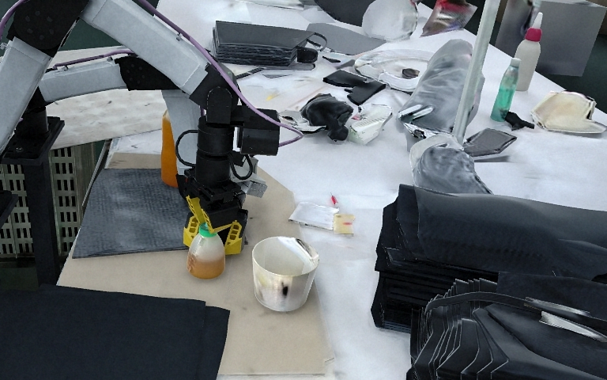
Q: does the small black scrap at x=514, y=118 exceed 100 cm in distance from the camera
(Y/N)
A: Y
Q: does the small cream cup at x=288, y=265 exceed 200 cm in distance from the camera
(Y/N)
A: N
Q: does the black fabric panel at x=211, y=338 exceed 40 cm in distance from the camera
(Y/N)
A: Y
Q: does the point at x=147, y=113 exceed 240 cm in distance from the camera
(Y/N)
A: N
